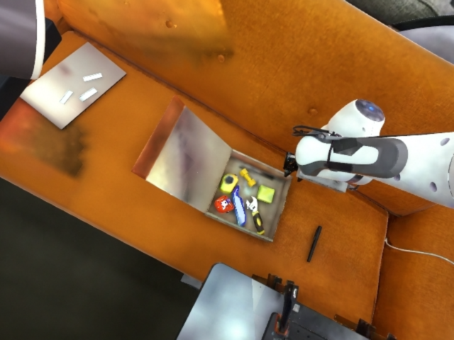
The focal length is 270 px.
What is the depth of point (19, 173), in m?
0.868
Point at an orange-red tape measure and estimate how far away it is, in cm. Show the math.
Location: (223, 202)
Opposite edges: (219, 198), (228, 212)
Apparent size = √((228 − 219)² + (212 − 198)²) = 17 px
True size ≈ 5.8 cm
Distance = focal length × true size / apparent size = 270 × 5.8 / 17 = 92.1 cm
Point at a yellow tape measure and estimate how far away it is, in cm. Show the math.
Location: (228, 188)
Opposite edges: (223, 192), (232, 174)
Apparent size = √((232 − 223)² + (192 − 174)²) = 20 px
True size ≈ 7.2 cm
Distance = focal length × true size / apparent size = 270 × 7.2 / 20 = 97.2 cm
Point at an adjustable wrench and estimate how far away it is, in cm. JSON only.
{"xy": [251, 206], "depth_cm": 95.4}
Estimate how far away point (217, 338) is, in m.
0.574
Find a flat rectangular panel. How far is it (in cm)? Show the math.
Location: (55, 84)
Opposite edges: (39, 112), (105, 56)
Apparent size = √((105 − 39)² + (112 − 56)²) = 87 px
True size ≈ 30.0 cm
Distance = focal length × true size / apparent size = 270 × 30.0 / 87 = 93.1 cm
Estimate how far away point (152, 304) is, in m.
1.222
